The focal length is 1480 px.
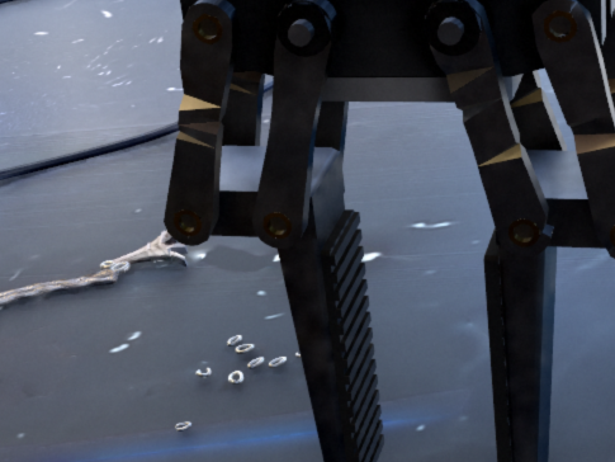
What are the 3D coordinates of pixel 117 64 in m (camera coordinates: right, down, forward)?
(-0.082, -0.072, 0.637)

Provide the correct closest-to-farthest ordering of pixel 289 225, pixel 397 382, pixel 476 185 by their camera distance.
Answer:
pixel 289 225 → pixel 397 382 → pixel 476 185

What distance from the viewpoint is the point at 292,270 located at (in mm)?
308

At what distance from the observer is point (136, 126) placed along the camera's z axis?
0.57 m

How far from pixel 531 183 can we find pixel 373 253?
187 mm

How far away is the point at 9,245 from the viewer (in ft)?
1.62

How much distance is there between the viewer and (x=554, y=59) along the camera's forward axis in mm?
265

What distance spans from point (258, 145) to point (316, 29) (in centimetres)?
5.6

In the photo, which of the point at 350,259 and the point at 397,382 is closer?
the point at 350,259

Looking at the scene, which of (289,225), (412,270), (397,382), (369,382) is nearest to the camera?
(289,225)

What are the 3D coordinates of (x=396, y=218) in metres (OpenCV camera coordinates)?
(0.029, -0.004, 0.482)

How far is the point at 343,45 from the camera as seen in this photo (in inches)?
11.04

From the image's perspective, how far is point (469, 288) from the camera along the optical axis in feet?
1.43

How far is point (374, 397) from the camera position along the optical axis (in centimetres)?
33.9

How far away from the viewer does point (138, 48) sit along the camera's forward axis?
0.65 meters

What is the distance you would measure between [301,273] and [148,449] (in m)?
0.10

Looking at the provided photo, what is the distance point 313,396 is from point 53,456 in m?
0.09

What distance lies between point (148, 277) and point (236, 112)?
15.3 cm

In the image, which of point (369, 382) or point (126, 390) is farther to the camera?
point (126, 390)

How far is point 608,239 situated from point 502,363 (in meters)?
0.04

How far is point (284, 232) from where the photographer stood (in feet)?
0.98

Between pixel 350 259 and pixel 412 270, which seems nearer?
pixel 350 259

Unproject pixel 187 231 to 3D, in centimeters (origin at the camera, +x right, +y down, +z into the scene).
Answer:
(-2.5, 0.0, 30.5)
